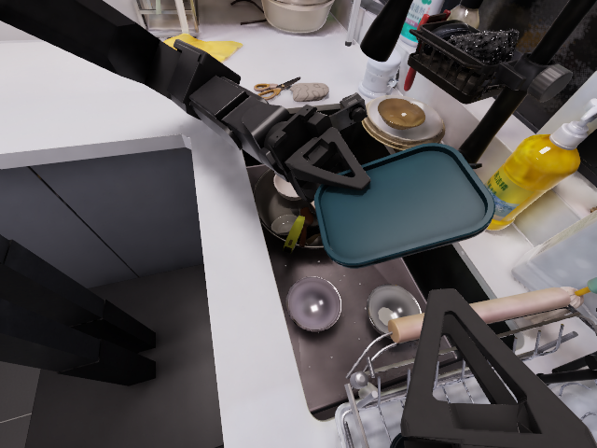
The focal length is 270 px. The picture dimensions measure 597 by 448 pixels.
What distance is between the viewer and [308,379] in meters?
0.545

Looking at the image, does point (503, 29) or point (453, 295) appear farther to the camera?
point (503, 29)

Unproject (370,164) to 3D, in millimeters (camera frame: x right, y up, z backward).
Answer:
(74, 61, -278)

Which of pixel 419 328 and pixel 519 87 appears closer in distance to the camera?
pixel 419 328

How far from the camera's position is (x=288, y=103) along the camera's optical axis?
2.500ft

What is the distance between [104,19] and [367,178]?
1.408 feet

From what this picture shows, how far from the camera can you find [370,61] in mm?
750

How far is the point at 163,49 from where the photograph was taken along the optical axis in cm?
50.3

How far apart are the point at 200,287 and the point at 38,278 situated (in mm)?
612

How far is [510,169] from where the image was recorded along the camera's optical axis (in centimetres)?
46.9

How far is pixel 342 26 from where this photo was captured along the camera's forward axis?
1.092 m

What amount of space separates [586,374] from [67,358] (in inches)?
31.59

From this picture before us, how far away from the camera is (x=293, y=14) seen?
94.7cm

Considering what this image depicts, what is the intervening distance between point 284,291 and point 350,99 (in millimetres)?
451

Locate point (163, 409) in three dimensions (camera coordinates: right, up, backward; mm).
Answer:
(-413, -567, -831)

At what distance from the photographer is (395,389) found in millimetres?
345

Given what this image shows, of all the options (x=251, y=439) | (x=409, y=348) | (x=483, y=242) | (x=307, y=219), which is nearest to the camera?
(x=251, y=439)
